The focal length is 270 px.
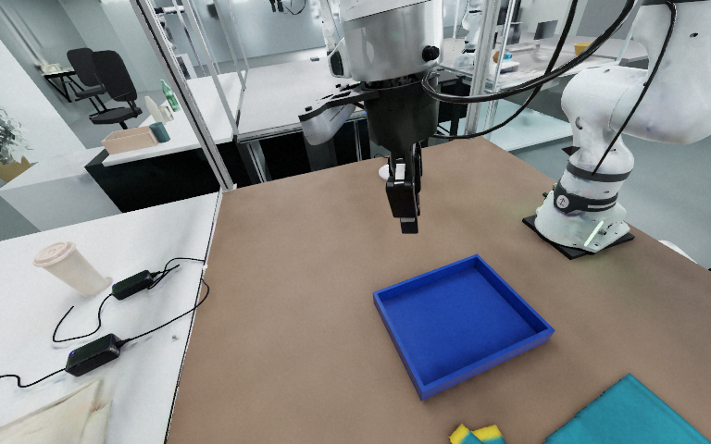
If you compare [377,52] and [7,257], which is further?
[7,257]

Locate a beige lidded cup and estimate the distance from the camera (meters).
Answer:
(56, 256), 0.669 meters

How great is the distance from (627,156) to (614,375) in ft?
1.42

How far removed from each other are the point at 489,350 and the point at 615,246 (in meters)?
0.49

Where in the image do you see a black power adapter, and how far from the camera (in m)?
[103, 349], 0.593 m

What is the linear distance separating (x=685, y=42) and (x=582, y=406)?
60.5 cm

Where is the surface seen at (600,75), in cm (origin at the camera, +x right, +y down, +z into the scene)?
(48.6, -29.2, 53.3)

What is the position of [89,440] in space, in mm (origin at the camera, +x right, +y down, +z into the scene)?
(-481, 395, 485)

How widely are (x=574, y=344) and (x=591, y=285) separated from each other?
177mm

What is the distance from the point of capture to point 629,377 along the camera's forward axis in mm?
472

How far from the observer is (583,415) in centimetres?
43.8

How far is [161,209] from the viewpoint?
1081mm

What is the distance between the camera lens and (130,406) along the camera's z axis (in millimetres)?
530

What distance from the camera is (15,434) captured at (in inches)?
19.69

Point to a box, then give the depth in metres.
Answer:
(467, 341), 0.549 metres

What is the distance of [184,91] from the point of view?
2.882 feet

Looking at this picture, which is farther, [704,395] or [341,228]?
[341,228]

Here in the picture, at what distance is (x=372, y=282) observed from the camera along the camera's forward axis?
2.268ft

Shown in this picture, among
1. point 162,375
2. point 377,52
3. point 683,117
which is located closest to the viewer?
point 377,52

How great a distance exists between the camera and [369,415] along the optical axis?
1.549ft
